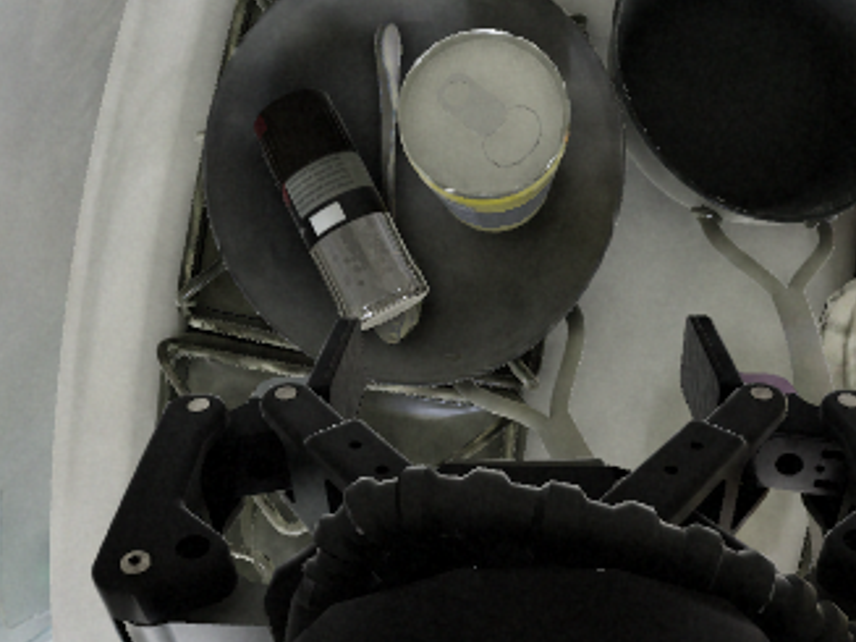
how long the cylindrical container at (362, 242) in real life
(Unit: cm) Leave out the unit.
10.5
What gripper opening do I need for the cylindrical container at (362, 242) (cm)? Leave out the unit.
4.2
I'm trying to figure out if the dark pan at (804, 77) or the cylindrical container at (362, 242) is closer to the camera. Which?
cylindrical container
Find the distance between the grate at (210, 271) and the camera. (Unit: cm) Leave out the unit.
38.1
